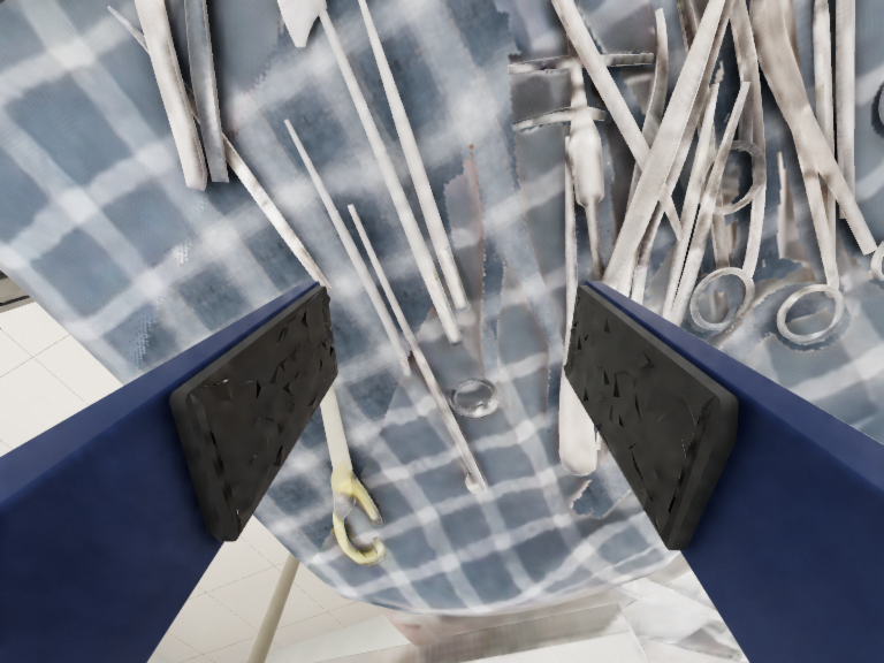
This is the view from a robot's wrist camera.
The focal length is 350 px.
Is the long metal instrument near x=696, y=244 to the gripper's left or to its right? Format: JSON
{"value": "right"}
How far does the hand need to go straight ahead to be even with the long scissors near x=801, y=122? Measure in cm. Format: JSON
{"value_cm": 7.7}
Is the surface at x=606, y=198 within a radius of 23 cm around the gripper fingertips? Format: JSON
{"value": true}
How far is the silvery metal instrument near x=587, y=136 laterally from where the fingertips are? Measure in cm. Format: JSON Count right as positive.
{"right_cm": 5.1}
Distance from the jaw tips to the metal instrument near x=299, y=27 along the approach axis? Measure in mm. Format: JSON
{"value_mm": 70}
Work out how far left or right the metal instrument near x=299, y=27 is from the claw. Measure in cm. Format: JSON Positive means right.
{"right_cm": -5.4}
